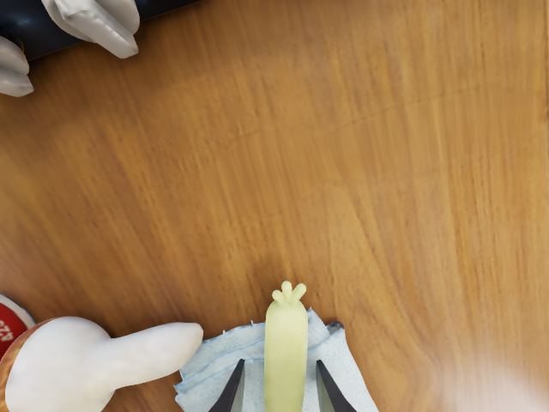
Point (110, 100) sits 100 mm from the camera.
Comparing point (165, 29) with point (406, 283), the nearer to the camera is point (165, 29).
The z-distance from the camera to point (131, 303) is 120 mm.
The image puts point (405, 239) at a depth of 115 mm.
